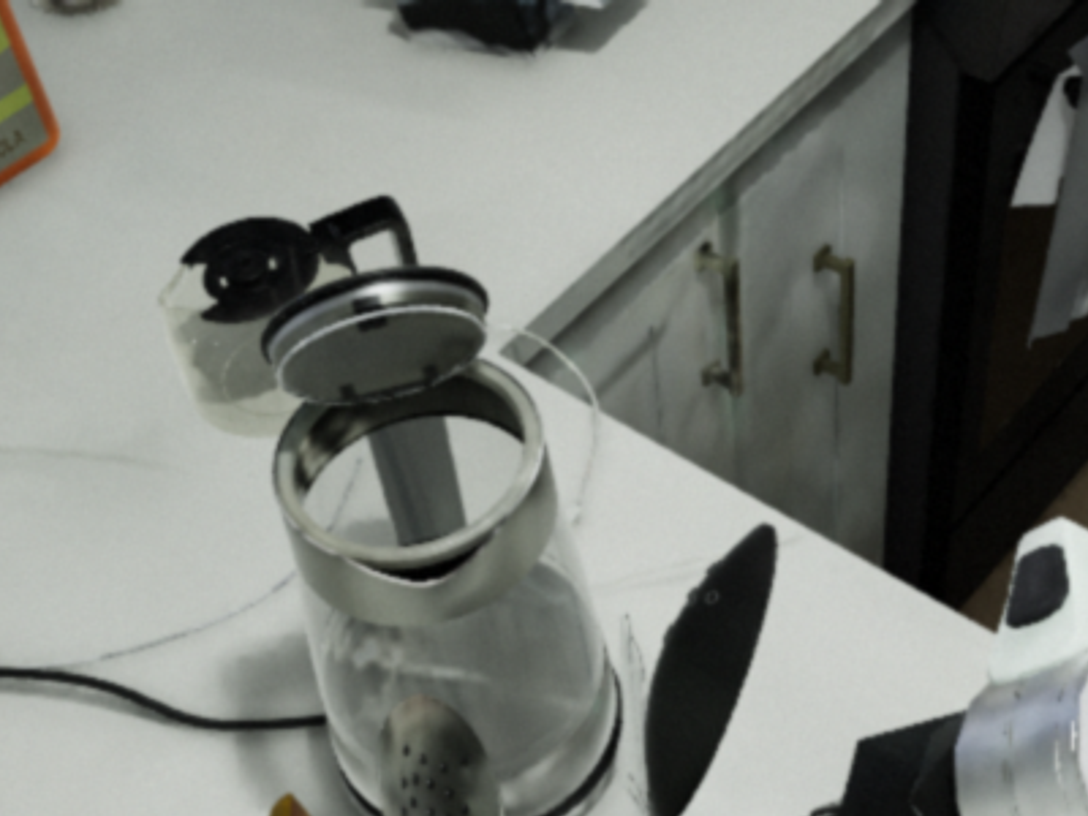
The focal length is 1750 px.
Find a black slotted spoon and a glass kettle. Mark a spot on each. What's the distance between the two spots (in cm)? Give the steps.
Black slotted spoon: pixel (705, 640), depth ~ 64.6 cm
Glass kettle: pixel (444, 597), depth ~ 74.3 cm
Difference in the image plane ~ 9.1 cm
Depth difference = 74.3 - 64.6 = 9.7 cm
Distance = sqrt(difference in the image plane**2 + depth difference**2) = sqrt(9.1**2 + 9.7**2) = 13.3 cm
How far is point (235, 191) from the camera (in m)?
1.291
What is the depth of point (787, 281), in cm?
143.0
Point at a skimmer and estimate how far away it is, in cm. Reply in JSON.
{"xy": [412, 773], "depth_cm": 66.0}
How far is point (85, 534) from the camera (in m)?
1.105
